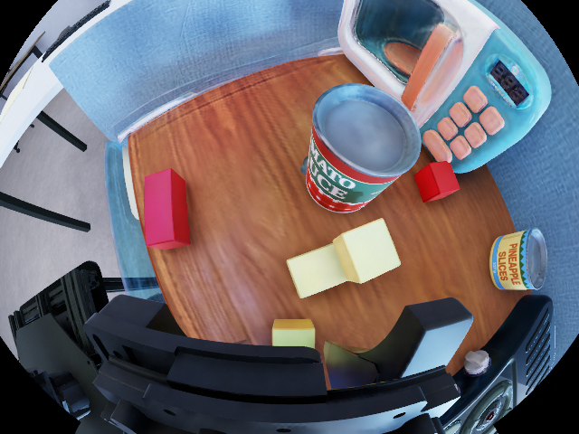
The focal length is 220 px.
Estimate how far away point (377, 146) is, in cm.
11.9
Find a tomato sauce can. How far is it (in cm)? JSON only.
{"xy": [338, 166], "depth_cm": 11.4}
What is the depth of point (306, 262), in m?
0.145
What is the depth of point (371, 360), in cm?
6.5
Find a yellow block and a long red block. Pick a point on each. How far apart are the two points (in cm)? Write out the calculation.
Yellow block: at (324, 276), depth ~ 14.3 cm
Long red block: at (175, 230), depth ~ 15.0 cm
Offset in the image plane ~ 11.4 cm
Depth offset = 15.0 - 14.3 = 0.7 cm
Straight-line distance = sqrt(offset in the image plane**2 + depth offset**2) = sqrt(11.4**2 + 0.7**2) = 11.4 cm
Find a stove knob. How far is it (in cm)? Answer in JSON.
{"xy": [480, 359], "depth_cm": 12.3}
